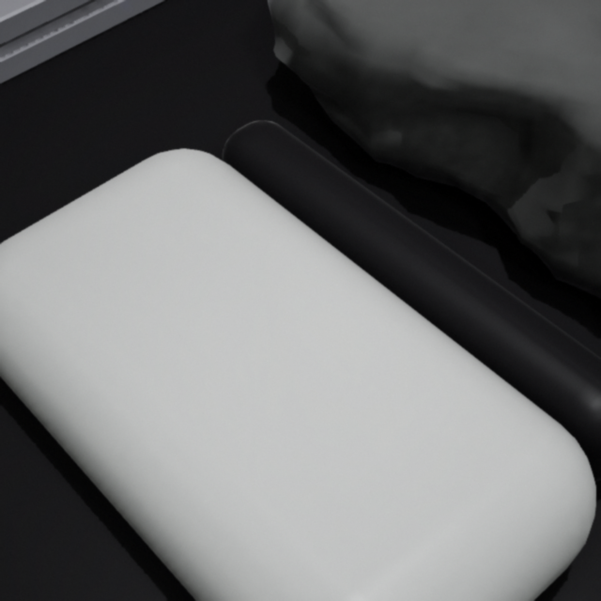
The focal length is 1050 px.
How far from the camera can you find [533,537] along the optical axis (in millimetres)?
237

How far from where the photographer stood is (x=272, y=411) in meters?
0.252

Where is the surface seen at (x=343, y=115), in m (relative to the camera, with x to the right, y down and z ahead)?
(0.015, -0.065, 0.369)

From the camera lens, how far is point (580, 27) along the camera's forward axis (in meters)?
0.291

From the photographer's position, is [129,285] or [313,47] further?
[313,47]

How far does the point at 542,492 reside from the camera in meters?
0.239

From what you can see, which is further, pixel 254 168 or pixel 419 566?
pixel 254 168

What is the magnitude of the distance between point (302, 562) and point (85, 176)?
0.198 meters

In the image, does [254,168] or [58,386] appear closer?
[58,386]

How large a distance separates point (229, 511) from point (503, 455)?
0.064m

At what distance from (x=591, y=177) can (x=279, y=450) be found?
116 mm

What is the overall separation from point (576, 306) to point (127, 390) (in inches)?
5.90

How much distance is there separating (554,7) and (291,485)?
0.512 ft

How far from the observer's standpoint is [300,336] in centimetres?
26.7

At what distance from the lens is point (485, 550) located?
0.231 meters

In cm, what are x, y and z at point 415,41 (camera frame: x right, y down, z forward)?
(3.5, -7.8, 31.8)

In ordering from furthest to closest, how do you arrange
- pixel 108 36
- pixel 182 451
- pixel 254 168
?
pixel 108 36, pixel 254 168, pixel 182 451

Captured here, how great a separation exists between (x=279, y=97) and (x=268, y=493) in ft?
0.675

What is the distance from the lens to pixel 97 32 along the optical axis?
1.417 feet

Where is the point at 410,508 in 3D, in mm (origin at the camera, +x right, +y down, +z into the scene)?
(25, 46, 234)

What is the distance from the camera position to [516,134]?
12.54 inches

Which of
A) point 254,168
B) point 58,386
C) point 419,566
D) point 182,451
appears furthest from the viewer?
point 254,168

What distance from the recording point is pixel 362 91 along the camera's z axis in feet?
1.128
